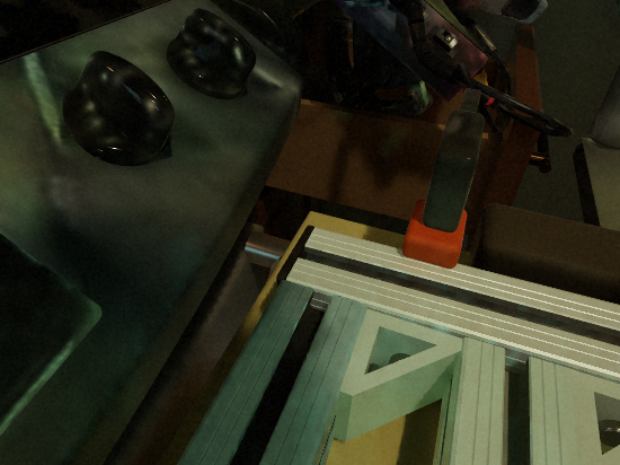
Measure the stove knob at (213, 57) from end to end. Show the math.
Real size ≈ 4.7 cm
Endpoints: (178, 33), (247, 80)
Size in the image = sqrt((247 - 178)^2 + (80 - 33)^2) = 83 px
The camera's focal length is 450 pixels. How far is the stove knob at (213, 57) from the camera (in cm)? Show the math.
Distance = focal length * real size / size in the image = 450 * 4.7 / 83 = 25.5 cm
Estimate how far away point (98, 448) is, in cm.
14.4
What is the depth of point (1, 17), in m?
0.259
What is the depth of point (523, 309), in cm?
18.2
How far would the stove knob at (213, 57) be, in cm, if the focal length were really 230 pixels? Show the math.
Distance = focal length * real size / size in the image = 230 * 4.7 / 83 = 13.0 cm
